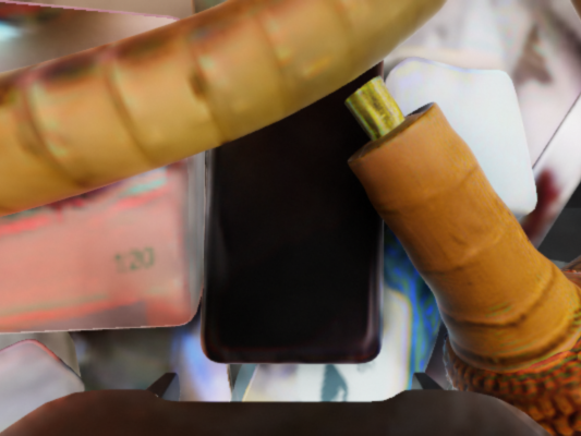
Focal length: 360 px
Let me know the depth of the surface at <3, 258>. Answer in millimeters.
=> ~120 mm.
Give the depth of the surface at <578, 39> relative to the camera. Answer in millimeters.
=> ~183 mm.
Estimate the camera's range to the surface at <226, 45>. Answer in millimeters.
=> ~93 mm.
What's the range from the camera to the surface at <186, 205>? Answer in millimeters.
=> ~127 mm.
How far is the surface at <71, 3> to the surface at <226, 45>? Answer in millimeters.
=> ~129 mm.
Give the depth of the surface at <291, 35> relative to the camera. Answer in millimeters.
=> ~95 mm.
does the surface at <408, 307> exceed 320 mm in distance from the camera
Answer yes or no.
=> No.
Let me know the depth of the surface at <71, 3>. Answer in millimeters.
=> ~172 mm.
